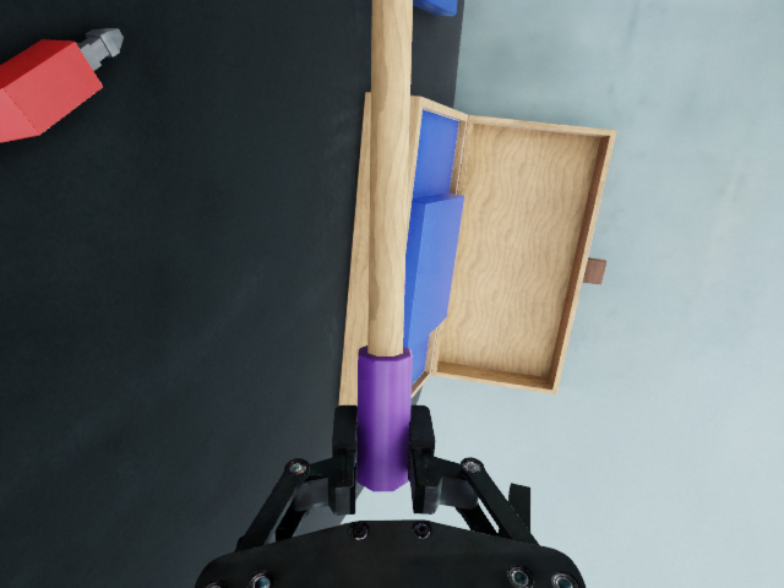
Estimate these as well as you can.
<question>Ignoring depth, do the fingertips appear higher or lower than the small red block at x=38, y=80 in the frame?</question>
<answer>Lower.</answer>
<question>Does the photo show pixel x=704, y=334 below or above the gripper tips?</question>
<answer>Above.</answer>
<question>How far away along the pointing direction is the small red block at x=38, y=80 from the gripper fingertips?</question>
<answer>About 0.6 in.</answer>
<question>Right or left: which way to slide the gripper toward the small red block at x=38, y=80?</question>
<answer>Left.</answer>
